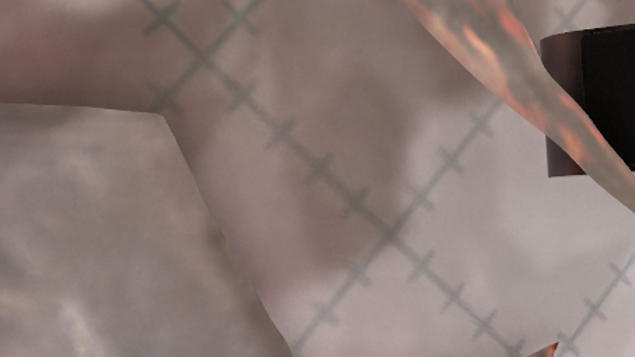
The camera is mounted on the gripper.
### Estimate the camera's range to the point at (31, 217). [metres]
0.117m

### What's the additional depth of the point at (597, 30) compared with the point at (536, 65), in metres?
0.021m

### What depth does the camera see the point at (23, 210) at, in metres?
0.116m

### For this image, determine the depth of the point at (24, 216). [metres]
0.116m

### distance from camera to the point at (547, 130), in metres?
0.107m

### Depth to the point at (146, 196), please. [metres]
0.120m

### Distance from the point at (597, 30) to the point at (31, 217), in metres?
0.088m

